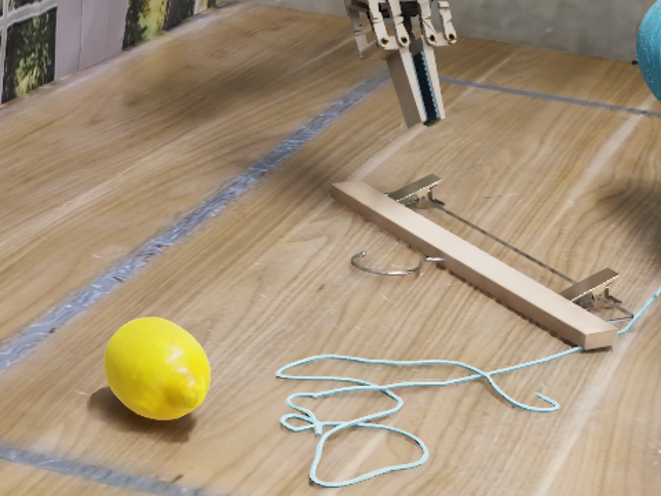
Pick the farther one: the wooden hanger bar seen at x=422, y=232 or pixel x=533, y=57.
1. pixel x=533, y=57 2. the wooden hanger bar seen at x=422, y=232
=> 1. pixel x=533, y=57
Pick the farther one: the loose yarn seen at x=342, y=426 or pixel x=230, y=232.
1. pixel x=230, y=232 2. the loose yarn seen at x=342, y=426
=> 1. pixel x=230, y=232
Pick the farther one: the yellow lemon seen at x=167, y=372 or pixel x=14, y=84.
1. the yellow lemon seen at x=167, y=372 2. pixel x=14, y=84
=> 2. pixel x=14, y=84
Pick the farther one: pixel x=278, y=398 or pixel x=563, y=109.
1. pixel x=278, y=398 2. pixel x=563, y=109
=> 2. pixel x=563, y=109
